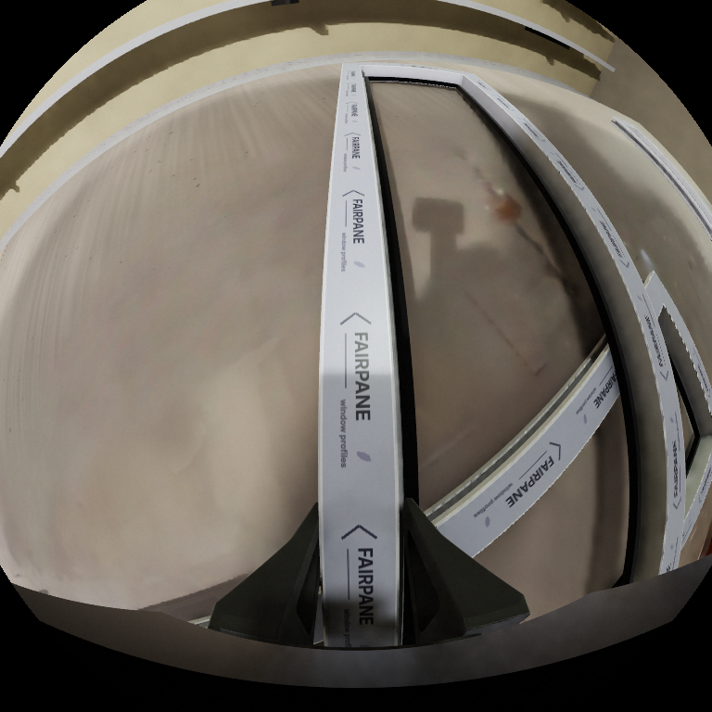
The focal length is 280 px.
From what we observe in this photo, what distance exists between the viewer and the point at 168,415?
0.177 meters

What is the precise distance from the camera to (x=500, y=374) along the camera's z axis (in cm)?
18.8

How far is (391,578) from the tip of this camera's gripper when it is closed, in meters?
0.037

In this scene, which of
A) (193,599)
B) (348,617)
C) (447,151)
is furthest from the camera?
(447,151)

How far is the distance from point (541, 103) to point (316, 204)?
693mm

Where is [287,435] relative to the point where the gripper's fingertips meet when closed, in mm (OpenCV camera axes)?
(-47, -22, 54)

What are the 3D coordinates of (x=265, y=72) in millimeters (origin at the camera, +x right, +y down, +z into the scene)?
(-488, -1529, 932)

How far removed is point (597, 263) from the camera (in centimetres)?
17.3

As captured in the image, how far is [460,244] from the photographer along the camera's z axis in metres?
0.222

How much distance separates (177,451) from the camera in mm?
170

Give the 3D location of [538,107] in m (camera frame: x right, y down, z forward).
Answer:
(0.411, -0.562, 0.369)

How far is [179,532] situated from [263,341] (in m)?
0.158

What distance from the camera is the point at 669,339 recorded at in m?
0.183

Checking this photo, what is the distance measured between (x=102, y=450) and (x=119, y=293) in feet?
0.497

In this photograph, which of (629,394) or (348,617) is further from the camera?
(629,394)

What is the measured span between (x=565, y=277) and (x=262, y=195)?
30.8cm

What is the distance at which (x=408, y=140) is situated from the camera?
0.900ft

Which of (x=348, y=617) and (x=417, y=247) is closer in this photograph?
(x=348, y=617)

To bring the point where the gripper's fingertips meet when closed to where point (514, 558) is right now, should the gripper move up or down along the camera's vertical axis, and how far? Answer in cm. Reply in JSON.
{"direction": "down", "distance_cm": 7.3}

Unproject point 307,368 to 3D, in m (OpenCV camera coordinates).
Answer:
(-0.033, 0.008, 0.189)

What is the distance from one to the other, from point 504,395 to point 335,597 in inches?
6.52

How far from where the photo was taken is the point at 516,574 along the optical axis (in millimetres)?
141

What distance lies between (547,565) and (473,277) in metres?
0.242

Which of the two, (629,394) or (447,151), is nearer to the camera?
(629,394)

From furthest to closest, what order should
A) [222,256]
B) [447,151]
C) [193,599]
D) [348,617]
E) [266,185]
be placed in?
[447,151]
[266,185]
[222,256]
[193,599]
[348,617]

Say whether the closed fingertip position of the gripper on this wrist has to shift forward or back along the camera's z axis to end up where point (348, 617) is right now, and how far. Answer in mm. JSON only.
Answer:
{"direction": "back", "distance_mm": 34}

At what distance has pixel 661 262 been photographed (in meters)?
0.238
